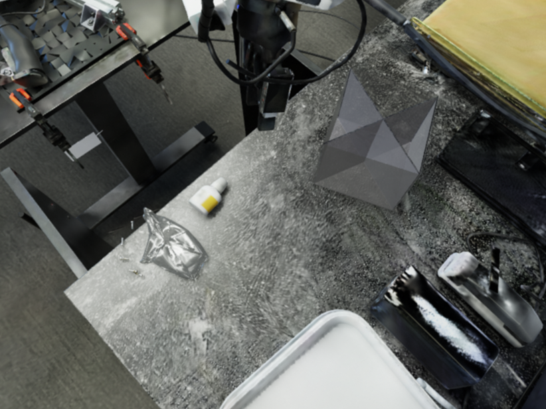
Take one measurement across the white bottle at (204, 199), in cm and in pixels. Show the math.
Actual size ≈ 4.8 cm
Edge pixels: (195, 209), (216, 189)
Apparent size = sqrt((216 - 195)^2 + (209 - 189)^2) = 29 px
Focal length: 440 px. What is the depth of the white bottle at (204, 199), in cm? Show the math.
Depth = focal length * actual size / apparent size = 440 * 4.8 / 29 = 72.8 cm
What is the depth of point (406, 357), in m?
0.68
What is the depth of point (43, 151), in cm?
171.2
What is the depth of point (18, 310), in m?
1.46
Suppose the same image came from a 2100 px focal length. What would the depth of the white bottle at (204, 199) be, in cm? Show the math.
Depth = focal length * actual size / apparent size = 2100 * 4.8 / 29 = 347.6 cm
